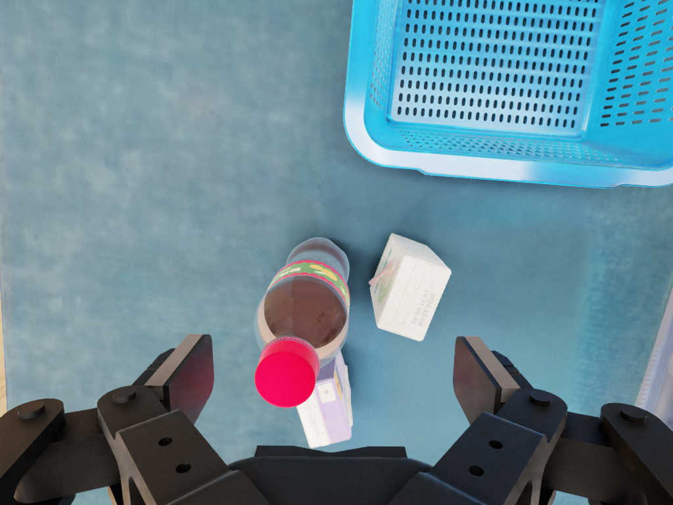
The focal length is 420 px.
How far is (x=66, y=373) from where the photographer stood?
475 millimetres

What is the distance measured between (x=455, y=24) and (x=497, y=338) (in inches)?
12.44

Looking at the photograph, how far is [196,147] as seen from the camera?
1.369ft

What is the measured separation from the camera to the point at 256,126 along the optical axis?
1.350 feet

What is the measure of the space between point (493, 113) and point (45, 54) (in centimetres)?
43.6

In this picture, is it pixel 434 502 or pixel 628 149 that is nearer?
pixel 434 502

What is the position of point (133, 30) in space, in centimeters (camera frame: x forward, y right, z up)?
(39.6, -19.3, 21.1)

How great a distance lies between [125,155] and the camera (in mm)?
421

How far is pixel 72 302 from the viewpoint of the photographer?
0.46 m

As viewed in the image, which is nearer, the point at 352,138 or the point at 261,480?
the point at 261,480

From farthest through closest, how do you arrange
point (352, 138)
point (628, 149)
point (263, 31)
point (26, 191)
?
point (26, 191) → point (263, 31) → point (628, 149) → point (352, 138)

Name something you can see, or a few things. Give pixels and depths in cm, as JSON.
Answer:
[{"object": "blue basket", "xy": [637, 145], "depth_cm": 34.2}, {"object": "cola bottle", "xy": [309, 269], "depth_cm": 29.3}, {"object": "white milk carton", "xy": [400, 273], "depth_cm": 32.9}]

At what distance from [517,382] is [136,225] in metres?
0.42

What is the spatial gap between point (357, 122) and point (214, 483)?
0.905ft

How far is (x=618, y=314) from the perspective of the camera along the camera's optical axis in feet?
1.45

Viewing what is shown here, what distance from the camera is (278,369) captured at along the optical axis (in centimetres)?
20.2

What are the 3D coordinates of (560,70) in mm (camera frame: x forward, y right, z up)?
(387, 209, 170)

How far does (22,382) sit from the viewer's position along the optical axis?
480mm
